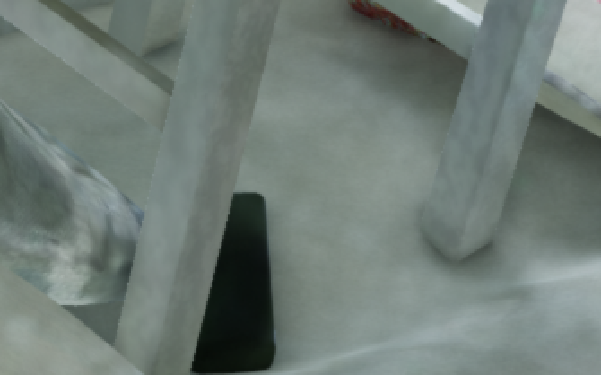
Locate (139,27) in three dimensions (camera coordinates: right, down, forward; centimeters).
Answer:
(-9.5, -9.4, 187.9)

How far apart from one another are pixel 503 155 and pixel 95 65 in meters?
0.257

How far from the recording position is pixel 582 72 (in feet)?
5.755

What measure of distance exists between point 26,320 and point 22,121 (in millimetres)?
325

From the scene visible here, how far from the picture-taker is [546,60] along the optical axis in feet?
5.579

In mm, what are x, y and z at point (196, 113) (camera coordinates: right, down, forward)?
(-50, -35, 1524)

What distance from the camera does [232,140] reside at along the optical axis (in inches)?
60.49

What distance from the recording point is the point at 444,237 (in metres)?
1.739

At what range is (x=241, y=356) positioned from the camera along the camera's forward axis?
64.03 inches

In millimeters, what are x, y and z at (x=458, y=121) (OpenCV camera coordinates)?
(85, -36, 1716)

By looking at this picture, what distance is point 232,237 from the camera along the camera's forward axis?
170.0 centimetres

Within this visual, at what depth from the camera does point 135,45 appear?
1884 mm

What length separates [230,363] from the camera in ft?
5.336

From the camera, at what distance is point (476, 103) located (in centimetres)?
170.5
